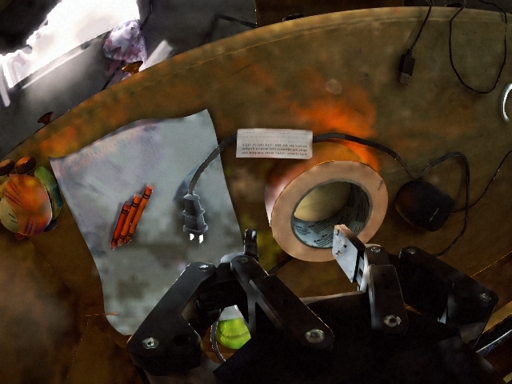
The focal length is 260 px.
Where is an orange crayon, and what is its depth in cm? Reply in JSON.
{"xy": [126, 223], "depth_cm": 27.3}
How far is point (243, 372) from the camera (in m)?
0.060
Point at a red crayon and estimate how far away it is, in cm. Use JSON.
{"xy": [115, 238], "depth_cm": 28.2}
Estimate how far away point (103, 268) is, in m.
0.313
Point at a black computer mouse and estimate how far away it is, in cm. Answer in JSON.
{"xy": [422, 200], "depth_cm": 26.2}
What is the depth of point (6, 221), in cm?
19.9
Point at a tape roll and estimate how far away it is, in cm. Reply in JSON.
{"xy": [290, 183], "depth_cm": 21.7}
